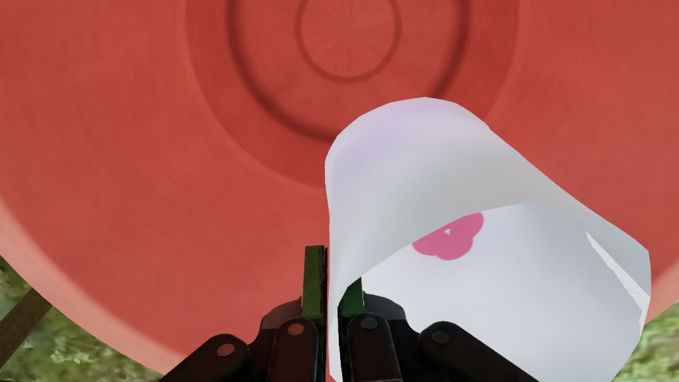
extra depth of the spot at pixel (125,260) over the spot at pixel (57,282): 1.1 in
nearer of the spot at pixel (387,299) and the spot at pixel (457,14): the spot at pixel (387,299)
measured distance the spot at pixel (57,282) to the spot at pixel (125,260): 1.2 in
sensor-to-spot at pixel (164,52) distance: 9.6 in
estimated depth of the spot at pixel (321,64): 14.3 in
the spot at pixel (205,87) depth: 11.6 in
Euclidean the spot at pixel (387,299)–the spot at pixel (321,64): 10.9 in
